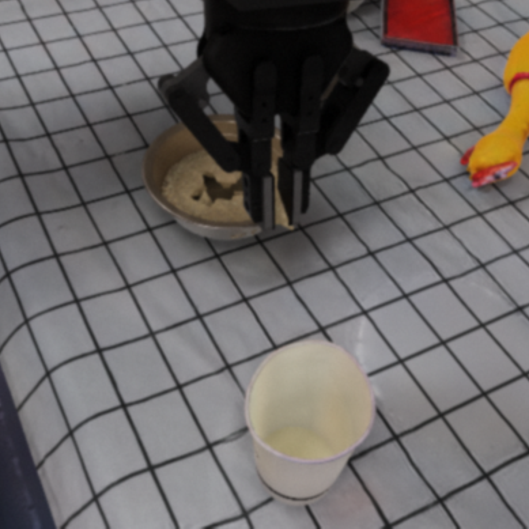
Can you estimate how wide the white cup at (x=309, y=404) actually is in centimeters?

6.8

For this image, determine the depth of the white cup at (x=309, y=404). (in centimeters)

46.9

If I'm looking through this camera, how far away is the metal bowl at (x=161, y=154) in centimeters?

60.5

